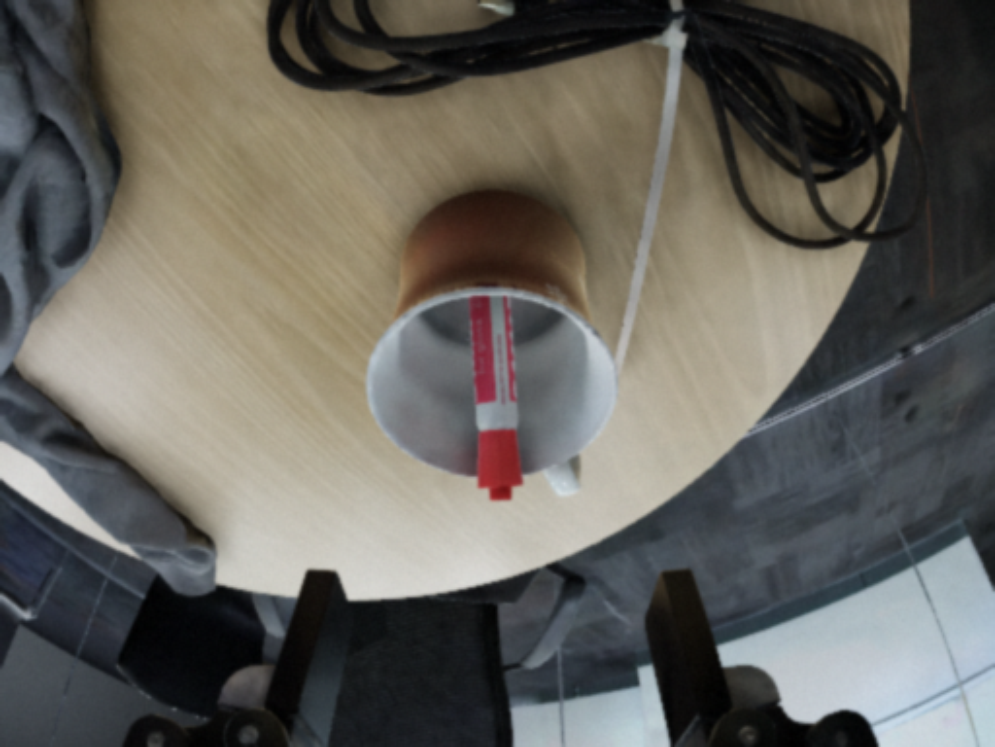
TCP approach distance the marker near (x=484, y=339):
0.11 m
the spot at pixel (x=743, y=425) depth (from camera):
0.33 m
the spot at pixel (x=628, y=473) offset from the gripper tips along pointing direction:
0.20 m
